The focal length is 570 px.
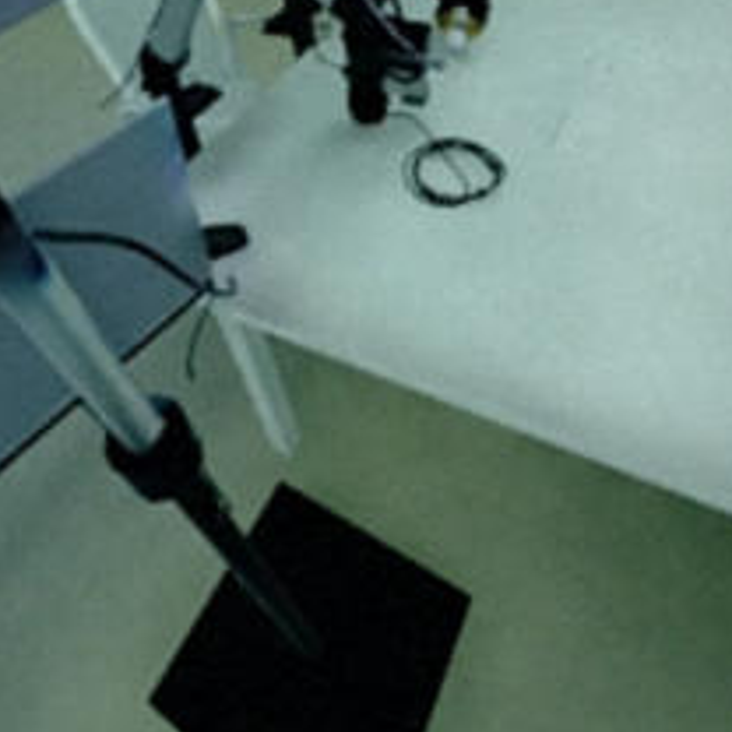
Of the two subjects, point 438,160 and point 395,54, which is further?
point 438,160

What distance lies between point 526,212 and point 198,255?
47.8 cm

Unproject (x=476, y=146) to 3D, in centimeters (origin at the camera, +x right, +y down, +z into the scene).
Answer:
(17.8, -34.8, 86.8)

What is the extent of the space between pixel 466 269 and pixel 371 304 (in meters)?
0.133

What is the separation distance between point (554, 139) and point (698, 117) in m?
0.218

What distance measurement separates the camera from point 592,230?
2.509 feet

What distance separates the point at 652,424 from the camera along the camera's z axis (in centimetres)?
63.1

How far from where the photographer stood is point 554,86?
943mm

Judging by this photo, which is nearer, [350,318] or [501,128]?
[350,318]

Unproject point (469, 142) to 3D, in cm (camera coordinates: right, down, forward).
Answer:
(16.8, -35.5, 87.1)

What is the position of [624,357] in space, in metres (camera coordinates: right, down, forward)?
(0.276, -0.019, 0.669)

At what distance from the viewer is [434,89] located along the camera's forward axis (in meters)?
0.969

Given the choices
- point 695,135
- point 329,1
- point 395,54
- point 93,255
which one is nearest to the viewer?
point 93,255

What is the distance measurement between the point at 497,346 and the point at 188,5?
668 mm

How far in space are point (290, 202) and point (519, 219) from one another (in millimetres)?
334

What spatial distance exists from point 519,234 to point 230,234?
0.398 metres

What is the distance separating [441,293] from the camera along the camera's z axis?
0.730 meters

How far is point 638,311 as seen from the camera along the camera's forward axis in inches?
27.45

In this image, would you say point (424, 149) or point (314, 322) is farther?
point (424, 149)

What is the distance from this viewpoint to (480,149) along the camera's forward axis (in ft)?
2.803

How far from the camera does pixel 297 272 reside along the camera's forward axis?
76.5cm

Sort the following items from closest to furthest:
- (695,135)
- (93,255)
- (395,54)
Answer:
(93,255), (395,54), (695,135)

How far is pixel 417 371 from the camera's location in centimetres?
67.7
